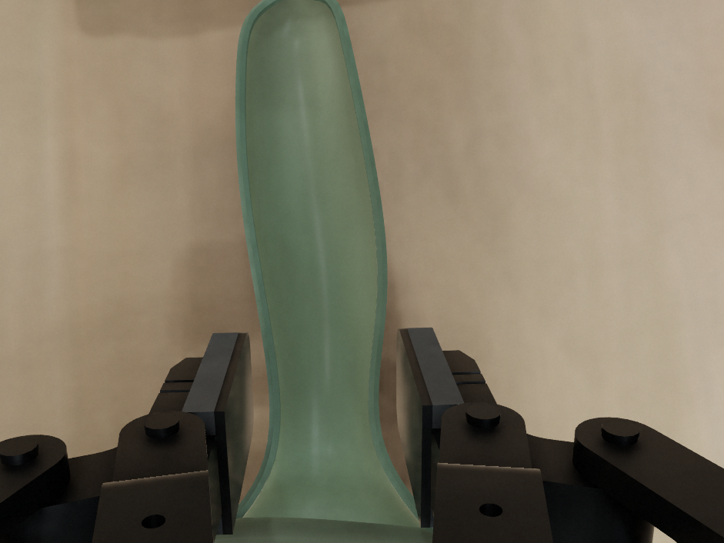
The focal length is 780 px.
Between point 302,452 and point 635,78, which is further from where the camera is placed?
point 635,78

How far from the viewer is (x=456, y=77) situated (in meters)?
0.244

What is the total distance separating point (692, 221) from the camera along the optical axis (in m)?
0.240

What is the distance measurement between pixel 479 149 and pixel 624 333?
0.070m

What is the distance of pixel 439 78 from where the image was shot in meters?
0.243

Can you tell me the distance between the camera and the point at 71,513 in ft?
0.338

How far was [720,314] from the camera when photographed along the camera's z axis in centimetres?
23.6

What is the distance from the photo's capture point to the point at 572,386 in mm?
229

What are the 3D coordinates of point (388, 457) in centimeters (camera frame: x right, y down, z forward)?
(0.5, 3.6, 15.1)

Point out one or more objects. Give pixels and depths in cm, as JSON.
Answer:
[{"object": "green lint roller", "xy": [337, 485], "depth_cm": 16.3}]

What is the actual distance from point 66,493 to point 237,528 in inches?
1.86

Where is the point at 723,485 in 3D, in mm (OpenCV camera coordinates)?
(45, 27, 96)

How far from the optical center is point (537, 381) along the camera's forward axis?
0.750 feet

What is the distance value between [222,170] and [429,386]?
0.424 ft

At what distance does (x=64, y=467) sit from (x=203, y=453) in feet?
0.062

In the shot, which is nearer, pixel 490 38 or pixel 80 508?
pixel 80 508

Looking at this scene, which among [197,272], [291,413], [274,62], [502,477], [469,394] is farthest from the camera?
[197,272]

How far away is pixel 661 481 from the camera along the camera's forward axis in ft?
0.319
